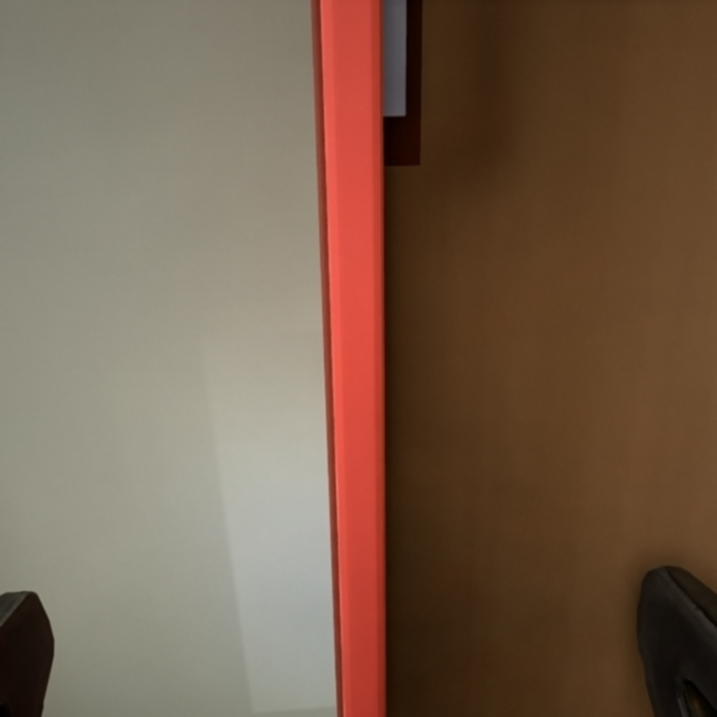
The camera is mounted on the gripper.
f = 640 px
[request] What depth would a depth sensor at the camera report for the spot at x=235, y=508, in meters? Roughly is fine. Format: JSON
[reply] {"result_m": 1.2}
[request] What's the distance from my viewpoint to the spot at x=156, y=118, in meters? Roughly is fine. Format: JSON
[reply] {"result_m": 0.9}
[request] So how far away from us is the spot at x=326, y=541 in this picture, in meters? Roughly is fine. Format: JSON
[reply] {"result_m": 1.3}
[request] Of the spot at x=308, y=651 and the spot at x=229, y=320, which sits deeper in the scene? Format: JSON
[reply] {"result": "spot at x=308, y=651"}
